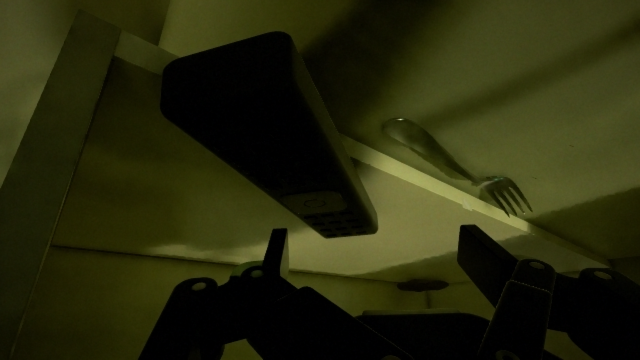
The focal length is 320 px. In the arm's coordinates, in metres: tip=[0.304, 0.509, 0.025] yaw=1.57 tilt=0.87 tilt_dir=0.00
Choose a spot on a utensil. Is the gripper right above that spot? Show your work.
Utensil: pixel (396, 125)
Where the gripper would land: (361, 139)
Gap right in the picture ≈ 0.017 m
Gap up in the picture ≈ 0.019 m
Picture right, in the arm's axes = (cos(yaw), sin(yaw)) = (cos(1.57), sin(1.57)) = (0.001, 1.000)
Picture up, in the arm's axes = (-sin(yaw), cos(yaw)) = (-1.000, 0.001)
Move = gap right × picture right + gap up × picture up = 0.017 × (0.001, 1.000) + 0.019 × (-1.000, 0.001) = (-0.019, 0.017) m
Goal = tip + move = (0.304, 0.509) + (-0.019, 0.017) = (0.285, 0.526) m
Length of the move = √((-0.019)² + 0.017²) = 0.025 m
Lined up (within 0.02 m)? 0.025 ≥ 0.02, so no
